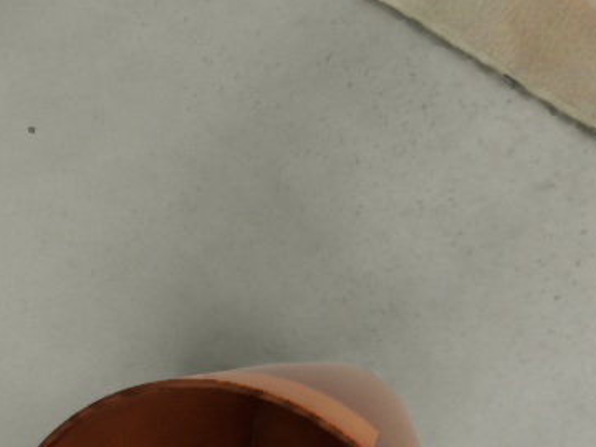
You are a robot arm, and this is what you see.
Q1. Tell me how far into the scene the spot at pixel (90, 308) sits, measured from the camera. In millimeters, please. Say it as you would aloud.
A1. Three hundred eight millimetres

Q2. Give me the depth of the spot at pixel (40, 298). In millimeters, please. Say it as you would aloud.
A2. Three hundred seventeen millimetres

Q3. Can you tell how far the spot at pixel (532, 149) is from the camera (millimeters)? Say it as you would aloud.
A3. Two hundred forty-eight millimetres

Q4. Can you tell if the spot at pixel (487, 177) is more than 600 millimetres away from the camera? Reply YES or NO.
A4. NO

